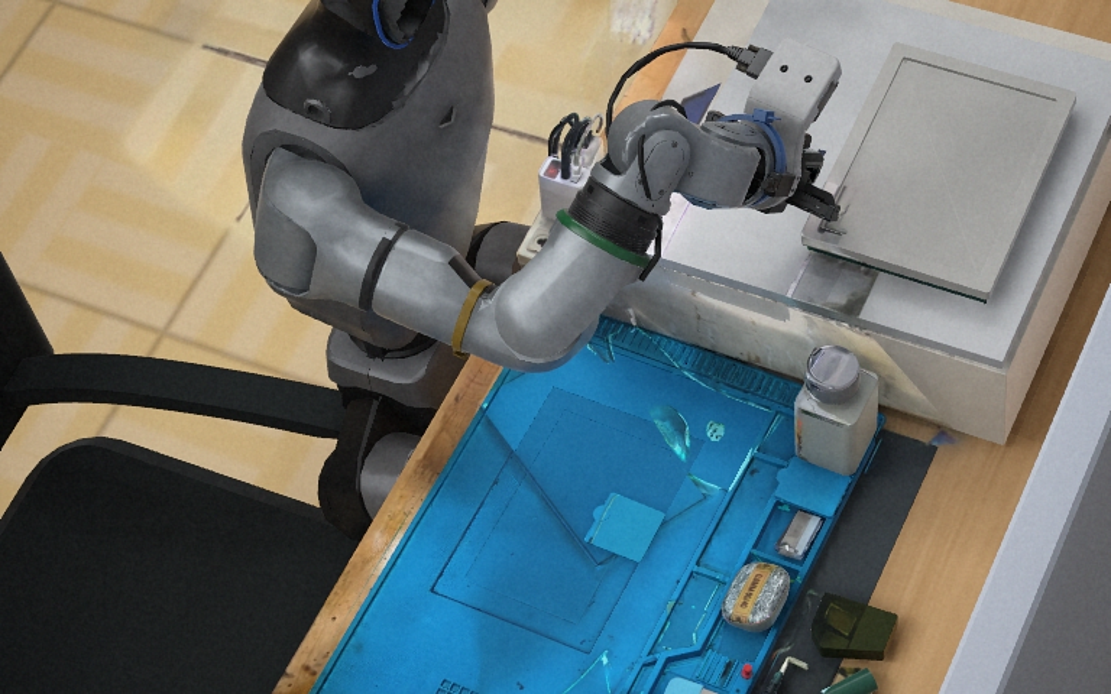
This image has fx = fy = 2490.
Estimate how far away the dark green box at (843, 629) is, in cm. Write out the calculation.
Real size ≈ 5.9 cm
Edge pixels: (813, 620), (889, 644)
Apparent size = √((889 − 813)² + (644 − 620)²) = 80 px
Depth = focal length × real size ÷ apparent size = 2490 × 5.9 ÷ 80 = 183.6 cm
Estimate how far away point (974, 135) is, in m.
1.918
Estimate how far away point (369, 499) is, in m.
2.088
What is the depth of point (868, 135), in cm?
193.0
